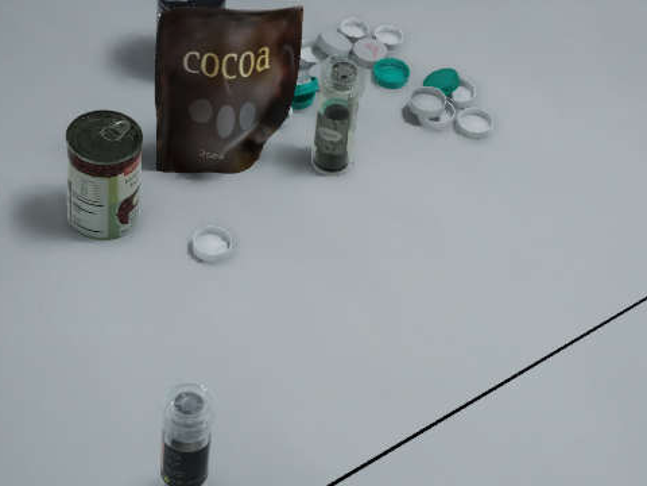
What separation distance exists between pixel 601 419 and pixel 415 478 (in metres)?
0.20

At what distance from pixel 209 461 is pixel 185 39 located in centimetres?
45.2

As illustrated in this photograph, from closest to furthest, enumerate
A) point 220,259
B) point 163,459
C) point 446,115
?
point 163,459
point 220,259
point 446,115

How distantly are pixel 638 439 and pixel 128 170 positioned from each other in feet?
1.81

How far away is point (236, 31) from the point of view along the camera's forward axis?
1959 mm

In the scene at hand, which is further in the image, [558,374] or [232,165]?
[232,165]

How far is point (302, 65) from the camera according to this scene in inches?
85.67

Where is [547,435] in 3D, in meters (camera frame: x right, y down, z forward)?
(0.211, 0.181, 1.852)

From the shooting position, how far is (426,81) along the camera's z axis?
2162 millimetres

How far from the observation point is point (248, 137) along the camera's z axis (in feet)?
6.72

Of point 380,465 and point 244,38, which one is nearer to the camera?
point 380,465

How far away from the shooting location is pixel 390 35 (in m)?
2.23

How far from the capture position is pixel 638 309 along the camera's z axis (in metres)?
1.97

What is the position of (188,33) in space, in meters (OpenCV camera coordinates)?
(-0.134, -0.207, 1.946)

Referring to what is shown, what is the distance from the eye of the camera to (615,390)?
189.7cm

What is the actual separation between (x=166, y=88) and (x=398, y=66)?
324 millimetres

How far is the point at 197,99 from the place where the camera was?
78.21 inches
